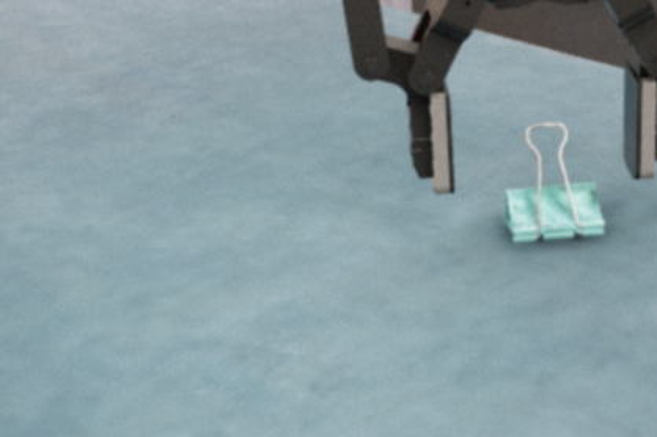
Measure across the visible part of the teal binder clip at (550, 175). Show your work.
Physical size ≈ 4.2 cm
Edges: (545, 122), (556, 238)
Size in the image = √((556 - 545)² + (238 - 122)²) = 117 px
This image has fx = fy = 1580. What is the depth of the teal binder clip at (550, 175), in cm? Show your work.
Distance = focal length · physical size / size in the image = 1580 · 4.2 / 117 = 56.7 cm
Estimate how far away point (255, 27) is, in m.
0.82
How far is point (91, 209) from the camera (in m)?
0.60
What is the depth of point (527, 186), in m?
0.60
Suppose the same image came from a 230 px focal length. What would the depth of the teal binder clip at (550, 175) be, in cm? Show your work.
Distance = focal length · physical size / size in the image = 230 · 4.2 / 117 = 8.3 cm
